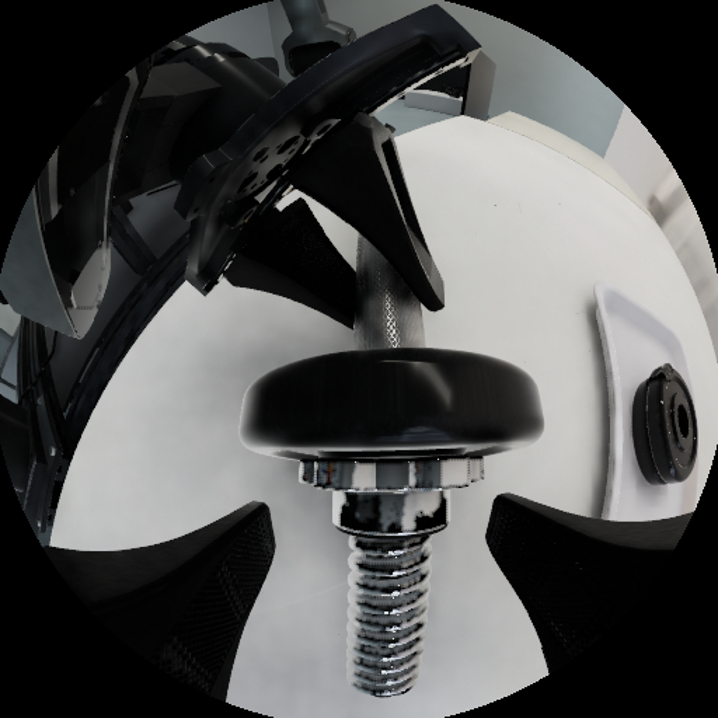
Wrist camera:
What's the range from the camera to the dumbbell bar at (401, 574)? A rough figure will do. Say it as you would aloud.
five centimetres
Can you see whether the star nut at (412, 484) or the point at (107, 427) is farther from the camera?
the point at (107, 427)
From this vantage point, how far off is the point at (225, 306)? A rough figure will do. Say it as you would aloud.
seventeen centimetres
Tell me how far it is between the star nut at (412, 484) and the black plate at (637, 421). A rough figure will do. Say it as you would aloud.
twenty centimetres
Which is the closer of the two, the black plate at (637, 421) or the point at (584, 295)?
the black plate at (637, 421)
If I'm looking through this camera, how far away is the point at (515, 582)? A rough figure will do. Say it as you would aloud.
five centimetres
